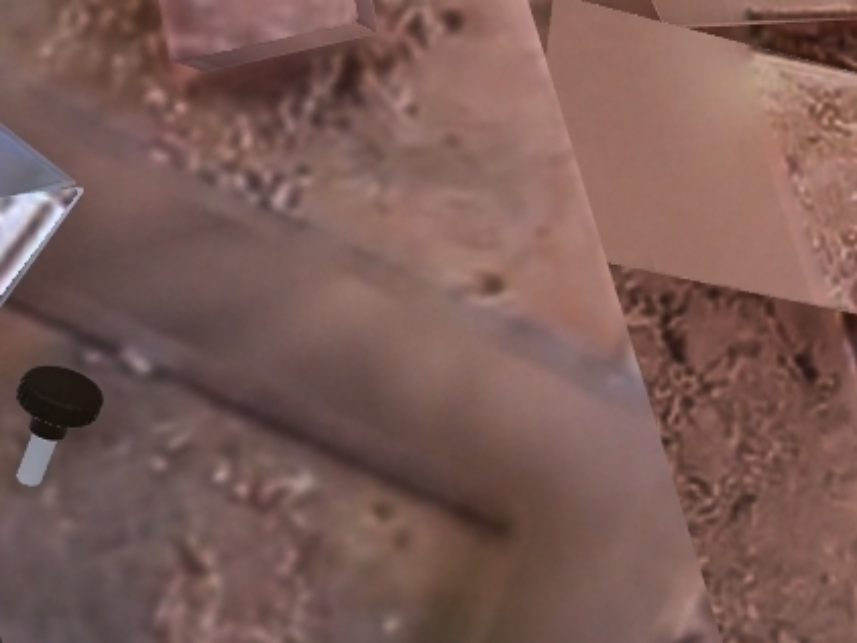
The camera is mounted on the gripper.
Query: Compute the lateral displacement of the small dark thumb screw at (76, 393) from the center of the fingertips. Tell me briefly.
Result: 4.3 inches left or so.
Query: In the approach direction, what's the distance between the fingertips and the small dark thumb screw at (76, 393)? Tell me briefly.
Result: 7.8 inches.
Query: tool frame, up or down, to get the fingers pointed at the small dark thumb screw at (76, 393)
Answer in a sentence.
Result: Move the gripper down.
